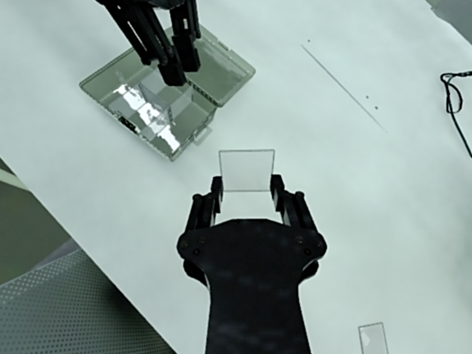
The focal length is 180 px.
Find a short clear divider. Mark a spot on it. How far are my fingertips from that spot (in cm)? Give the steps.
Where the fingertips would meet: pixel (247, 182), depth ≈ 17.6 cm
Short clear divider: pixel (236, 175), depth ≈ 17.3 cm
Ahead = object depth - fingertip depth = 17.3 - 17.6 = -0.3 cm
Right of the fingertips ≈ -1.0 cm
Down from the fingertips ≈ -0.5 cm
Distance = √(ahead² + right² + down²) = √((-0.3)² + (-1.0)² + (-0.5)²) = 1.2 cm
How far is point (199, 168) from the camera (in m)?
0.30
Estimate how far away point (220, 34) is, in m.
0.38
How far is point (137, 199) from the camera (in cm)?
26.7
